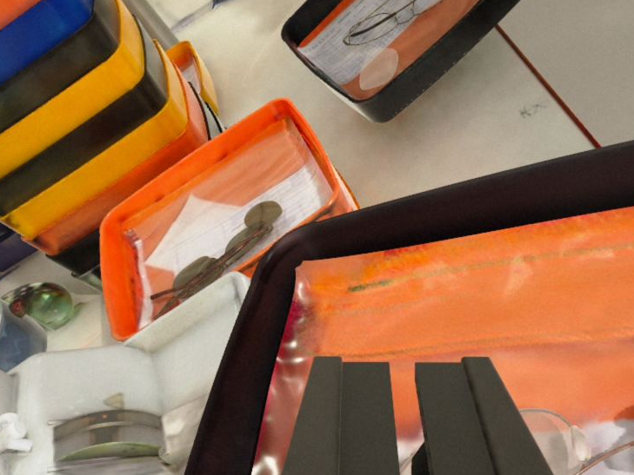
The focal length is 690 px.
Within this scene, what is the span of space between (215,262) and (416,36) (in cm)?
30.6

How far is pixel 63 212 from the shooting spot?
0.720 meters

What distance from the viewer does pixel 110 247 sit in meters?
0.664

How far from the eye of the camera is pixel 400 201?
0.777 feet

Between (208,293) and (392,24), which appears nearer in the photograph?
(208,293)

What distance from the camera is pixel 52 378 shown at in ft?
1.582

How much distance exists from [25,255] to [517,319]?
2.833 feet

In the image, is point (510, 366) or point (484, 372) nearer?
point (484, 372)

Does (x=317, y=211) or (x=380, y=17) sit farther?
(x=380, y=17)

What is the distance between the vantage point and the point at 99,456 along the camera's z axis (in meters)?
0.440

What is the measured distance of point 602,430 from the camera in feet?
0.616

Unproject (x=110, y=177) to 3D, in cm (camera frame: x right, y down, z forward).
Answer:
(-20.9, -6.1, 70.8)

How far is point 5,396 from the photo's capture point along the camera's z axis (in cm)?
47.3

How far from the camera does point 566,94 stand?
1.885 metres

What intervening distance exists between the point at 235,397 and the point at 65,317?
626 mm

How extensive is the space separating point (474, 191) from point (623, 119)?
5.583ft

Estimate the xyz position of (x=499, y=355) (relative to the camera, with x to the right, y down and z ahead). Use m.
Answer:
(0.058, 0.038, 0.216)
